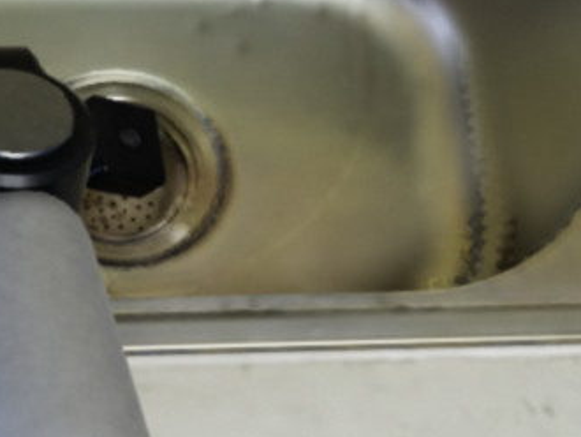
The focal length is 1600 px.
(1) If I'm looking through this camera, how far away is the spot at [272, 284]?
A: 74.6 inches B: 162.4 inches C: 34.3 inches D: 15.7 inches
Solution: C
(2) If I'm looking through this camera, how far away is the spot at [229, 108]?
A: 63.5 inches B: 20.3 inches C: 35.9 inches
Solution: C
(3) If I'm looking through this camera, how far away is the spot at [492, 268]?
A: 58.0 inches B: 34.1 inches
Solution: B
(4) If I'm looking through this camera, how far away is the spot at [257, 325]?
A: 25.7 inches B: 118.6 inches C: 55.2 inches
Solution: A
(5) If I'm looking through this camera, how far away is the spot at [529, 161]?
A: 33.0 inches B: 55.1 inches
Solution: A
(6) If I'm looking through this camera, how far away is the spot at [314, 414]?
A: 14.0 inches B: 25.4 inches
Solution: B
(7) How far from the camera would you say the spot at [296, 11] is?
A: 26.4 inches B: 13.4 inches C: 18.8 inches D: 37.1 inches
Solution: D
